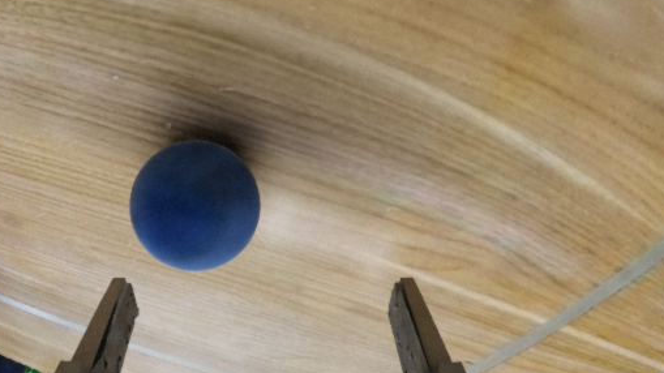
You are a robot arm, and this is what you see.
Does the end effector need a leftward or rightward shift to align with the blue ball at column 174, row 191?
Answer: Left
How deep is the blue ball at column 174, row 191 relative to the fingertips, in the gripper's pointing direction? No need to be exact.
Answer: 0.04 m
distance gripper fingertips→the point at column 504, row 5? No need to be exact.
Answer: 0.13 m
